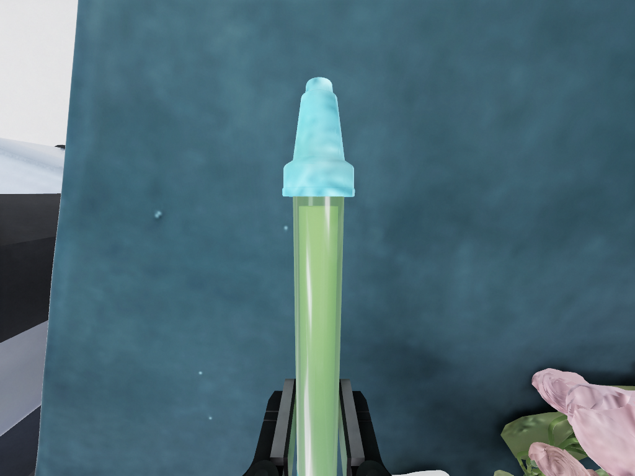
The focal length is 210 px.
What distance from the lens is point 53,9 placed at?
768 millimetres

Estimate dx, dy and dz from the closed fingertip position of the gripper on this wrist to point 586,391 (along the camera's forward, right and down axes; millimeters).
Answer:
(68, 226, 42)

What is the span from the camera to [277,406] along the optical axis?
0.337 ft

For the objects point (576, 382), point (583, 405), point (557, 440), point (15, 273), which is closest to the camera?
point (583, 405)

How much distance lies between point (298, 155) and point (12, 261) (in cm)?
39.2

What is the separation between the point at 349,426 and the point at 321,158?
11.0 centimetres

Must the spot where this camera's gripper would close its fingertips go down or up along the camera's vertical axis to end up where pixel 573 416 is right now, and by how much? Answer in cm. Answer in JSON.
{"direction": "down", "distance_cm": 6.5}

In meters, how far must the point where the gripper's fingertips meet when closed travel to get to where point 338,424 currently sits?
0.01

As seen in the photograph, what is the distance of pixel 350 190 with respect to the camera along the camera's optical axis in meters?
0.08

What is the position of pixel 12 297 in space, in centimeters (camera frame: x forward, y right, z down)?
(26.4, -37.6, 7.4)

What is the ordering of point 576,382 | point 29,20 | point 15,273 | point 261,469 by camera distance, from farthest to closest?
point 29,20, point 15,273, point 576,382, point 261,469

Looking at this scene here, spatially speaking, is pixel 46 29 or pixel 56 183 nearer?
pixel 56 183

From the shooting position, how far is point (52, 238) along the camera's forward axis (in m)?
0.28

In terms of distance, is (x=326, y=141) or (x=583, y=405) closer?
(x=326, y=141)

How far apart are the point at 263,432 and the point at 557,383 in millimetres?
278

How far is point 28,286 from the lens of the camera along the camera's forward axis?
27.6 centimetres

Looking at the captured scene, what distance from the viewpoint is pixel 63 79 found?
0.82 meters

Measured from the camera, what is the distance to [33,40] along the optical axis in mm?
789

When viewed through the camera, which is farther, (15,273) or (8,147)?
(8,147)

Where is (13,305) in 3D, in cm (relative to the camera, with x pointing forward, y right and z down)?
(26.8, -38.1, 8.4)

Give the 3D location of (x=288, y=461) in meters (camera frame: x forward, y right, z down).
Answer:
(0.083, -0.011, 0.086)

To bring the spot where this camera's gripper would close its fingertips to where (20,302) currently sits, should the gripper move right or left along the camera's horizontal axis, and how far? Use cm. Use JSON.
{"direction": "left", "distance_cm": 38.1}

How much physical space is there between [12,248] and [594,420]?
58.2 centimetres

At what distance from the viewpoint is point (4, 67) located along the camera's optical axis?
80.8 cm

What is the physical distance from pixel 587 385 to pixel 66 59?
154.8 centimetres

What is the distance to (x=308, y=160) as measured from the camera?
7.7 centimetres

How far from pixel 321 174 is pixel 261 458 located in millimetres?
111
